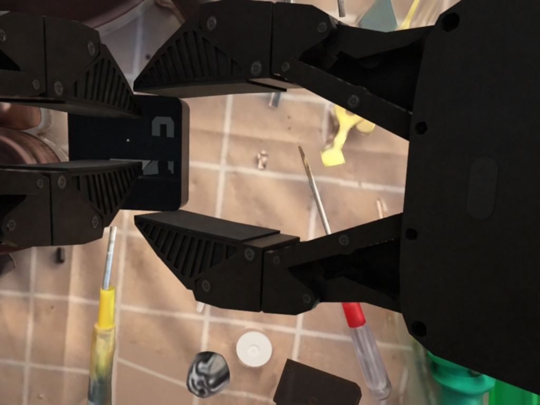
the small white disc located at <251, 345> range from camera: 217 millimeters.
distance camera to the red collared screwdriver located at <363, 333>: 202 millimeters.
estimated depth of the yellow collared screwdriver located at <106, 309>: 210 millimeters.
